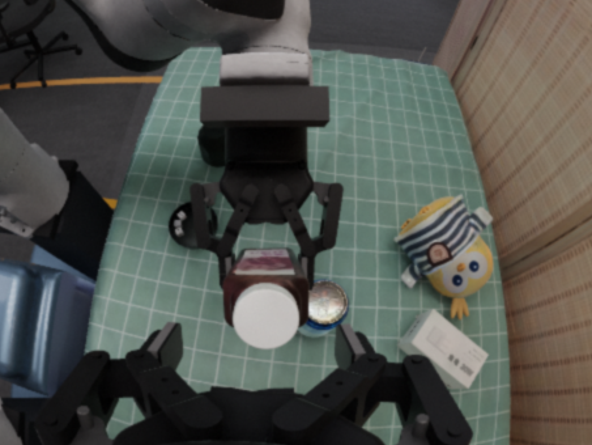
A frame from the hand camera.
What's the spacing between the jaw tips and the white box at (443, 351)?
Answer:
about 35.5 cm
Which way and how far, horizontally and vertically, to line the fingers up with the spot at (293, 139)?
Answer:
2.6 cm right, 12.2 cm up
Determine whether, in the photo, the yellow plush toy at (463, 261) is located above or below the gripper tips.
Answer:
above
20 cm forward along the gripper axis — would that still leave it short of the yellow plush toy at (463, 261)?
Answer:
yes
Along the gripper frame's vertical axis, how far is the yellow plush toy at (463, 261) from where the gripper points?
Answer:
2.6 cm down
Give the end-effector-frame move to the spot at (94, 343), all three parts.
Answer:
27.2 cm left, 16.9 cm down, 25.7 cm forward
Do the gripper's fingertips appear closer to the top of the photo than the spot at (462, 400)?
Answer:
yes
